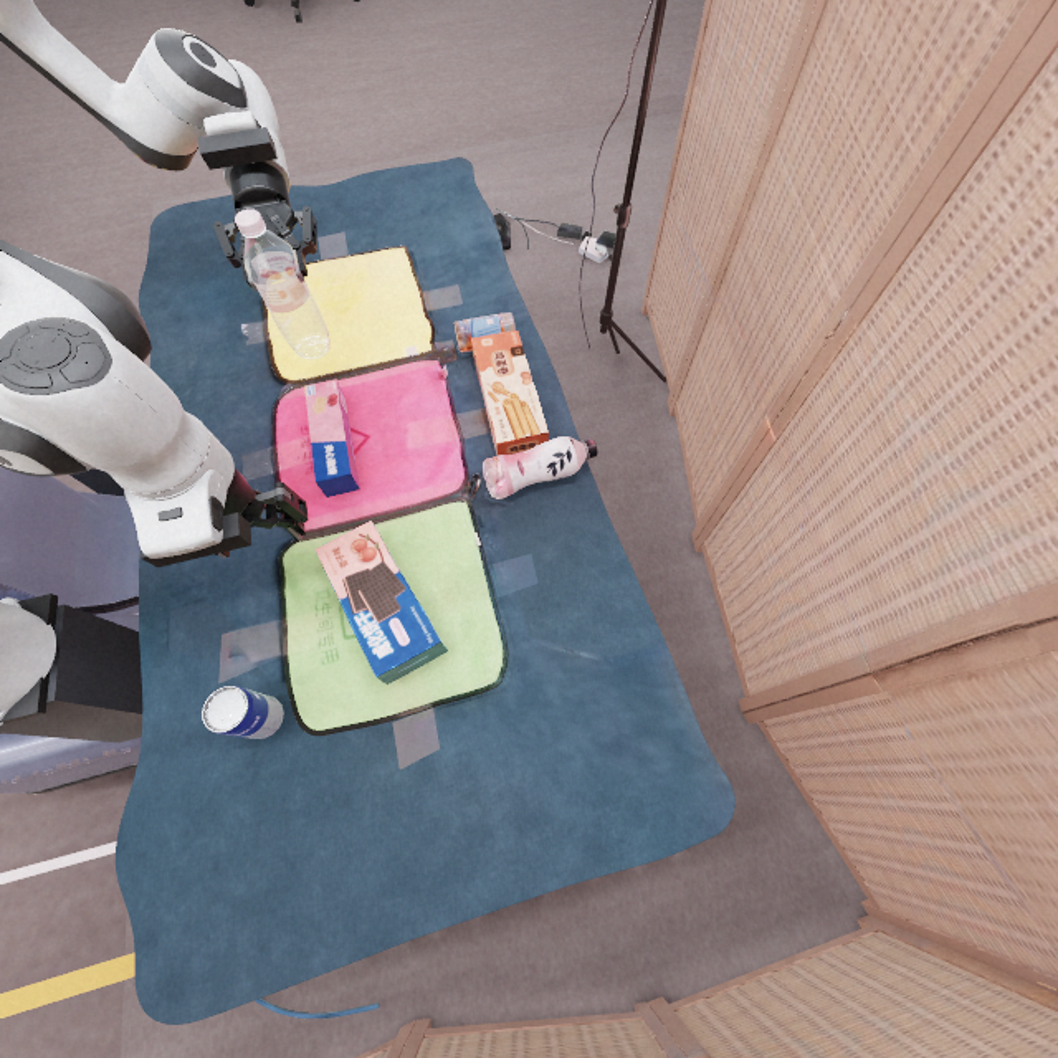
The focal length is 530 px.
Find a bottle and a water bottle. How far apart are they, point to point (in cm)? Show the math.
Bottle: at (505, 475), depth ≈ 80.2 cm
Water bottle: at (296, 296), depth ≈ 76.1 cm
Offset across the image ≈ 38.8 cm
Depth offset = 80.2 − 76.1 = 4.1 cm
Straight-line distance = √(offset across the image² + depth offset²) = √(38.8² + 4.1²) = 39.0 cm
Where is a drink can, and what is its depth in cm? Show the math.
Position in the image: (257, 716)
Edge pixels: (203, 705), (282, 719)
Apparent size = √((282 − 203)² + (719 − 705)²) = 80 px
Physical size ≈ 10.0 cm
Distance from the camera = focal length × physical size ÷ apparent size = 530 × 10.0 ÷ 80 = 66.2 cm
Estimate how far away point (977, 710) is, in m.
0.710
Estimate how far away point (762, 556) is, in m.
1.191
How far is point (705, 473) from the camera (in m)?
1.490
